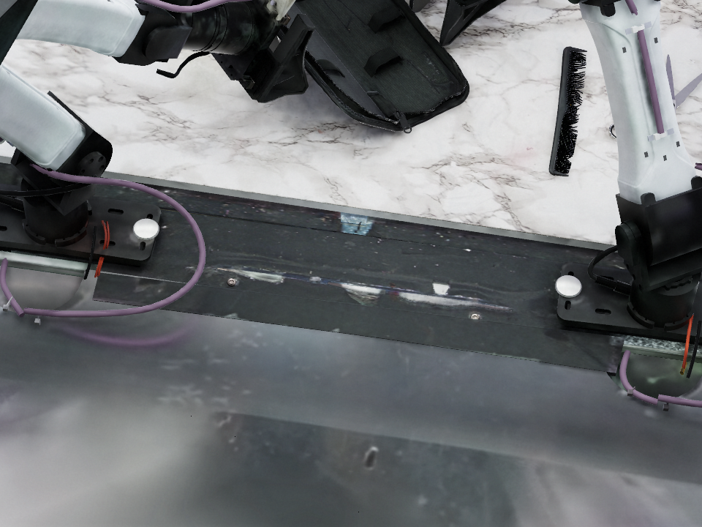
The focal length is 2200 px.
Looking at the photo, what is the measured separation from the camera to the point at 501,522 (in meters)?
2.04

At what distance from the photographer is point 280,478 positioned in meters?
2.06

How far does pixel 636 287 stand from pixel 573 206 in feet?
0.52

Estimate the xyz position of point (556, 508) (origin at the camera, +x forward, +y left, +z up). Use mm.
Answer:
(2052, -192, -229)

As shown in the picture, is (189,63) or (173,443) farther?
(189,63)

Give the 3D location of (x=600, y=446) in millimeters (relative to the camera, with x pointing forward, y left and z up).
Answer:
(2092, -238, -174)

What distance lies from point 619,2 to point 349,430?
476mm

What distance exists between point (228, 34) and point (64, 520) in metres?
0.50

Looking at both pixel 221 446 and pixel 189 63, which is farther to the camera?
pixel 189 63

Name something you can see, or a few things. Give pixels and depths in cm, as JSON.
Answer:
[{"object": "black comb", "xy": [566, 92], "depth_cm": 233.4}]

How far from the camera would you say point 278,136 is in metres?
2.29

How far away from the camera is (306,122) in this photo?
2.31 m

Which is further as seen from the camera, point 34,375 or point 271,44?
point 271,44

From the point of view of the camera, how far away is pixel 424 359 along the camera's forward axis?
2.14m

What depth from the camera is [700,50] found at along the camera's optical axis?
2.38 metres

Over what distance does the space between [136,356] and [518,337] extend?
0.37 m

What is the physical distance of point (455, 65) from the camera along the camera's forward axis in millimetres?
2342

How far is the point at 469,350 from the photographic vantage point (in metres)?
2.15
